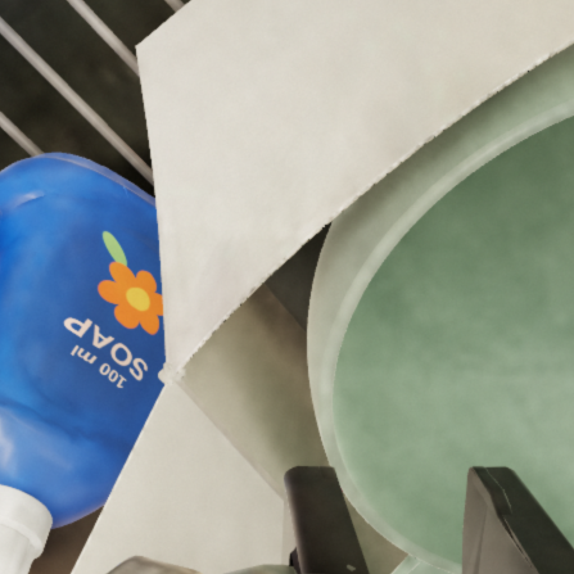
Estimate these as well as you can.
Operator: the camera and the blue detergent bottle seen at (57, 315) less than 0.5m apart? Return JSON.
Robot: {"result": true}
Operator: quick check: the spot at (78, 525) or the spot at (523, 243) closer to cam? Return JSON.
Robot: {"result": "spot at (523, 243)"}
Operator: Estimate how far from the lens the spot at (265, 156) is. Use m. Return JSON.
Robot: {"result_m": 0.218}
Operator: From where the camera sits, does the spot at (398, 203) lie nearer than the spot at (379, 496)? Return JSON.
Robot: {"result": true}
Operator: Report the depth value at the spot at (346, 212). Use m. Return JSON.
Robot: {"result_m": 0.207}
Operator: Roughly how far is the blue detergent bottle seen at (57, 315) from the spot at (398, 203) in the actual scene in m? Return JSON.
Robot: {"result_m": 0.117}
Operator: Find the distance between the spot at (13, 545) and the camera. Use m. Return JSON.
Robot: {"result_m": 0.252}
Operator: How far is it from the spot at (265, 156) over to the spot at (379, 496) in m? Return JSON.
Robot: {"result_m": 0.074}
